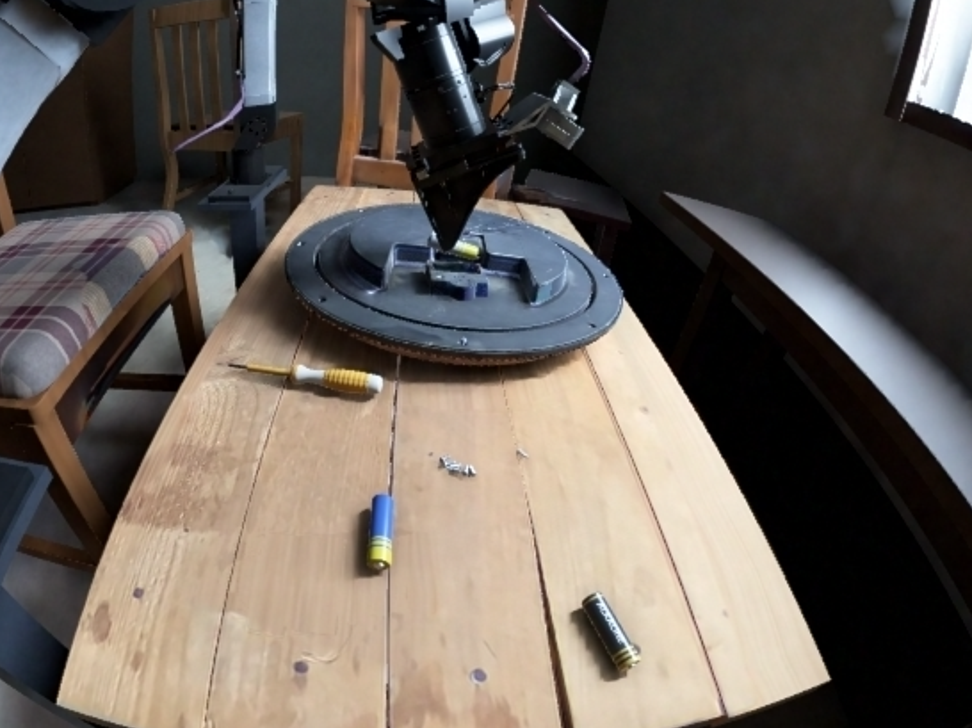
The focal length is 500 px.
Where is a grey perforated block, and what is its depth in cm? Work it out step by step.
Pixel: (465, 278)
Edges: (427, 279), (489, 283)
Size in the image = sqrt((489 - 427)^2 + (283 - 279)^2) = 62 px
Actual size ≈ 6.1 cm
Depth = focal length * actual size / size in the image = 500 * 6.1 / 62 = 49.2 cm
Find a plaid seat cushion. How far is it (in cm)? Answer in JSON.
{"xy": [57, 267], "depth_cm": 40.3}
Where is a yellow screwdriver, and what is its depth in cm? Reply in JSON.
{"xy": [323, 378], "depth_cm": 38.3}
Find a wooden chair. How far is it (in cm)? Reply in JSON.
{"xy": [48, 422], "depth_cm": 32.5}
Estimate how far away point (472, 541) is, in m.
0.304
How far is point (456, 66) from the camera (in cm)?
34.4
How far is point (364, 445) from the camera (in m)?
0.352
